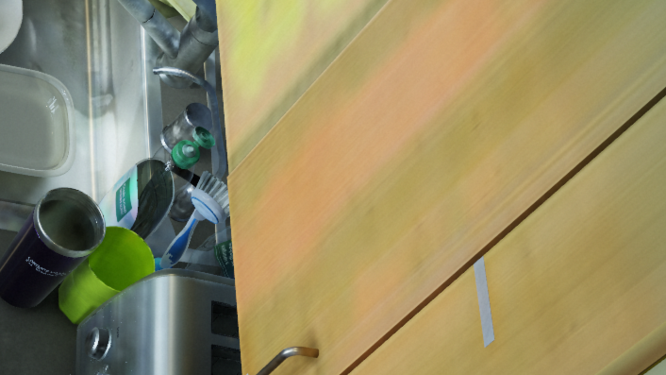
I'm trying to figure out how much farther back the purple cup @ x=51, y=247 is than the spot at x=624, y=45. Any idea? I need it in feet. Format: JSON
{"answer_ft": 2.8}
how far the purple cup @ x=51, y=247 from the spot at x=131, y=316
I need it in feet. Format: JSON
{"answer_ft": 0.4}
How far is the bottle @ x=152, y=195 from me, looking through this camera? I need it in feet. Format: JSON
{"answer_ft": 8.9}
